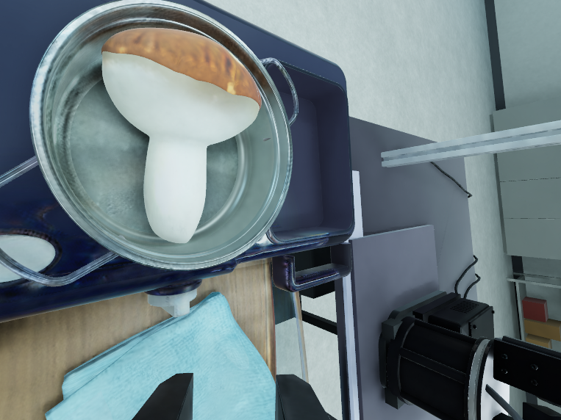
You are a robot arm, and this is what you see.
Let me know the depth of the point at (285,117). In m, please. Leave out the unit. 0.131
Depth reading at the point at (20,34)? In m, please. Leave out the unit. 0.091
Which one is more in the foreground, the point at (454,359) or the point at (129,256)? point at (129,256)
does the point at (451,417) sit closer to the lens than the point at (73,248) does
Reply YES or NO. NO.
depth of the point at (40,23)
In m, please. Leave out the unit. 0.095
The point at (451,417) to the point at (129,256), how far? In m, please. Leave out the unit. 0.348
